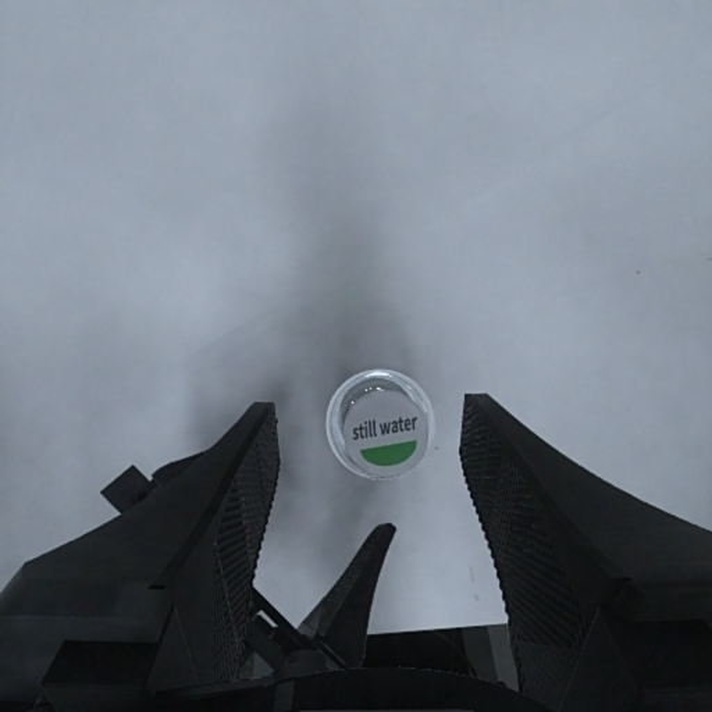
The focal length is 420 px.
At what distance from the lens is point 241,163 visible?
14.06 inches

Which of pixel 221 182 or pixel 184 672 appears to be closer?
pixel 184 672

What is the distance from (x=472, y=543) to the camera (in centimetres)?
31.7

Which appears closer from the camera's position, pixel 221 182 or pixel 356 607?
pixel 356 607

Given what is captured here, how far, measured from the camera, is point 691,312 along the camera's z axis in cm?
33.2

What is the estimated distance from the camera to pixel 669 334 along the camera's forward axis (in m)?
0.330

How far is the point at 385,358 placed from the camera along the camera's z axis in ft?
1.097

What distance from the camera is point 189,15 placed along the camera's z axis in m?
0.375

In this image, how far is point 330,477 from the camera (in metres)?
0.325

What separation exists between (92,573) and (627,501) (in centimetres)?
8.1

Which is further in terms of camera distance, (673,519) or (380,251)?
(380,251)

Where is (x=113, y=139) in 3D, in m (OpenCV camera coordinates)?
(-0.210, -0.188, 0.363)

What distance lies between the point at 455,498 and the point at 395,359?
116 millimetres

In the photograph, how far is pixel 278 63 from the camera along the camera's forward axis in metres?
0.367

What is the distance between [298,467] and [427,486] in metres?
0.101

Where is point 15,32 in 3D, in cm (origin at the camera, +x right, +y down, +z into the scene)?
(-30.7, -29.2, 37.8)

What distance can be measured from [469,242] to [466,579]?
0.860ft
